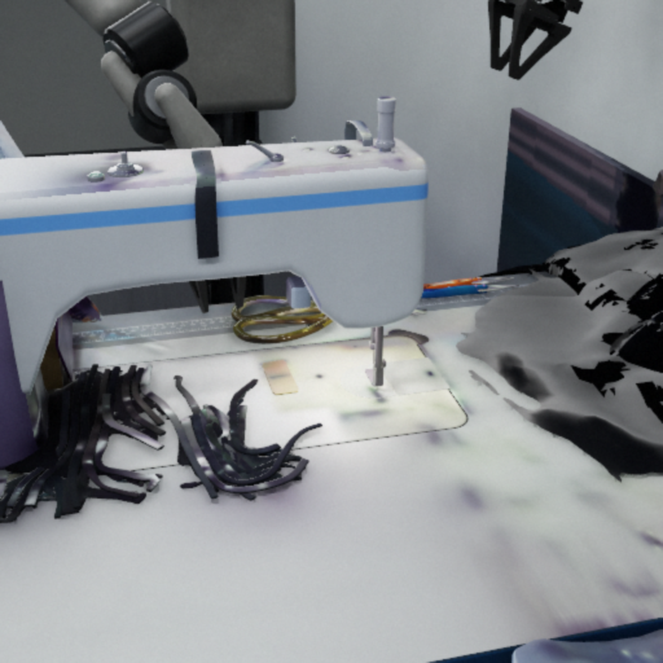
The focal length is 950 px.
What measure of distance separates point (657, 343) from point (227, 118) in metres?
0.816

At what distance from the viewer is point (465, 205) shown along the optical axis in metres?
2.033

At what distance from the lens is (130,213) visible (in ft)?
2.251

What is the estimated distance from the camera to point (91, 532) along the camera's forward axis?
67.6cm

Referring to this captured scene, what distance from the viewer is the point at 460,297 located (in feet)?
3.405

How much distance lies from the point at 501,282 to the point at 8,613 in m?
0.659

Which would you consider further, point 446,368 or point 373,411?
point 446,368

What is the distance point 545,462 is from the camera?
756 millimetres

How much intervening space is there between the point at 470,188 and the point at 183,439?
135.0cm

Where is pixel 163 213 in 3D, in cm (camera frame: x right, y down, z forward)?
(-12.3, -8.7, 69.3)

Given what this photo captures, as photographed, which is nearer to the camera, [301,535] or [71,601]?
[71,601]

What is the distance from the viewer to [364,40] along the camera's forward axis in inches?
103.05

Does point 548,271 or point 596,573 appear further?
point 548,271

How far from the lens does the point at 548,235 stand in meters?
1.630

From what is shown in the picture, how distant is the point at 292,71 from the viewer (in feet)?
4.341

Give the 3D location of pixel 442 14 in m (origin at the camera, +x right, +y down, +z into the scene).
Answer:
(0.239, -0.684, 2.043)

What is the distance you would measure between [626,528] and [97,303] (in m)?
2.298
